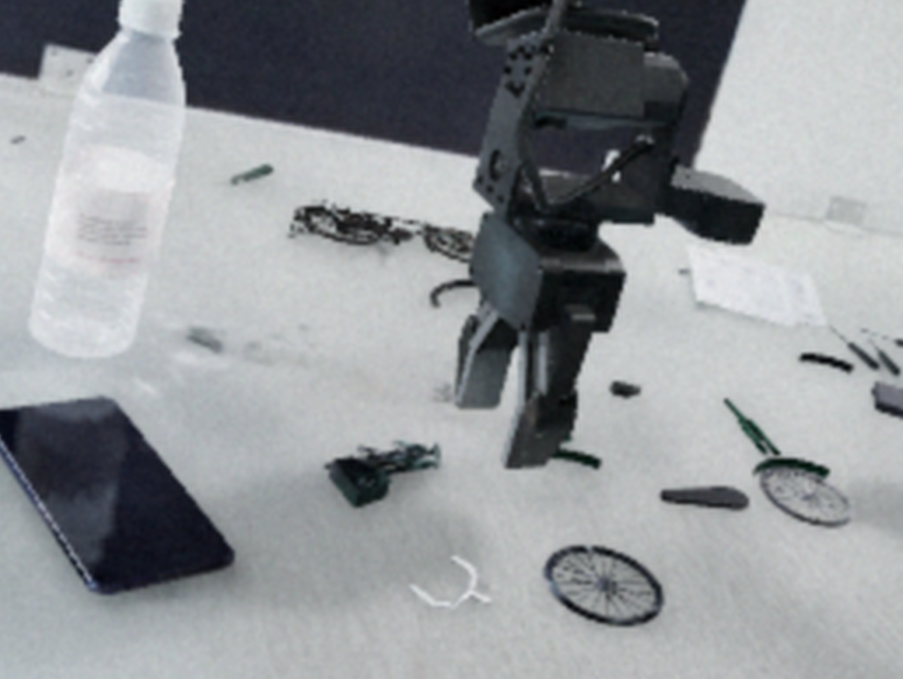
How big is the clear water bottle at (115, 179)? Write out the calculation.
Real size ≈ 20.5 cm
Endpoints: (80, 356), (145, 31)
Apparent size = √((145 − 80)² + (356 − 31)²) = 331 px
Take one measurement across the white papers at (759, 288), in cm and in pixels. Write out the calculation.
Real size ≈ 12.9 cm
Endpoints: (693, 269), (818, 305)
Apparent size = √((818 − 693)² + (305 − 269)²) = 130 px
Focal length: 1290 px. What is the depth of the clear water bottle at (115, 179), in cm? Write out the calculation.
Depth = focal length × real size / apparent size = 1290 × 20.5 / 331 = 79.9 cm
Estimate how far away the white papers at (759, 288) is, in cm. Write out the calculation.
Depth = focal length × real size / apparent size = 1290 × 12.9 / 130 = 128.0 cm
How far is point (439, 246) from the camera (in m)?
1.124
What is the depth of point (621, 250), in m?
1.248
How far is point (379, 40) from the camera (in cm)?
130.9
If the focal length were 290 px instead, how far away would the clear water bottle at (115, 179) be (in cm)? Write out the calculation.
Depth = focal length × real size / apparent size = 290 × 20.5 / 331 = 18.0 cm
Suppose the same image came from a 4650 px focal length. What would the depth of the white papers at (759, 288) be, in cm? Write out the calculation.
Depth = focal length × real size / apparent size = 4650 × 12.9 / 130 = 461.4 cm
